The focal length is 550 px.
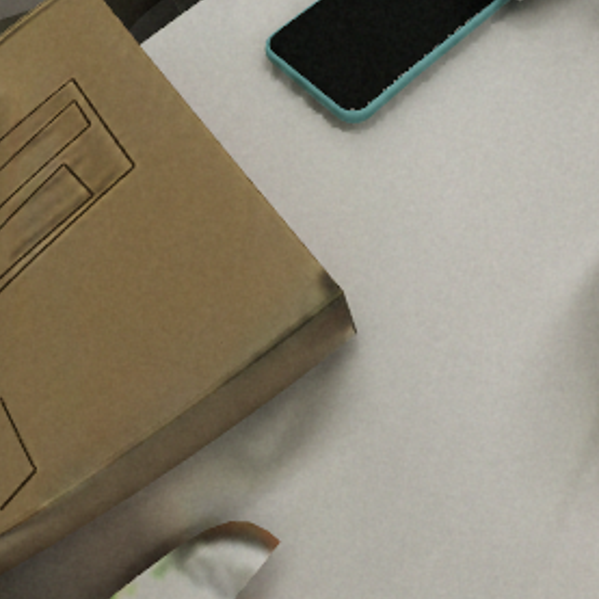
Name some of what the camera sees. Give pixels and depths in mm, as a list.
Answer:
- phone (409,27): 245 mm
- large brown cardboard box (68,338): 161 mm

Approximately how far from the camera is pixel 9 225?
0.173 meters

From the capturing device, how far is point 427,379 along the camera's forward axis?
0.726 ft

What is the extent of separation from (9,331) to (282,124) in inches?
6.24

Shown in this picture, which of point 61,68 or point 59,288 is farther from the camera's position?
point 61,68

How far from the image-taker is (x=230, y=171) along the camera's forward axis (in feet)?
0.540

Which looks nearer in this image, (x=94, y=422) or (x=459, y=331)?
(x=94, y=422)

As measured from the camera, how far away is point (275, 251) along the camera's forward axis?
0.157 m

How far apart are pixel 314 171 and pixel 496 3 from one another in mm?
132

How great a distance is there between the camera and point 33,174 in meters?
0.176

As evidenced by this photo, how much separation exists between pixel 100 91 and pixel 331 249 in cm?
11.7

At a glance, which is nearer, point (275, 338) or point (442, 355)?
point (275, 338)

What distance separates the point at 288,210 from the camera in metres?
0.245

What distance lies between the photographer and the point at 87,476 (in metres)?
0.152

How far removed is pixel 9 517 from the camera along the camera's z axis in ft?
0.497

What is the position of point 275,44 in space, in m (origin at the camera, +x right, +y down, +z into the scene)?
(-0.012, -0.126, 0.254)

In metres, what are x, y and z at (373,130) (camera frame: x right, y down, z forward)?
(0.035, -0.078, 0.247)
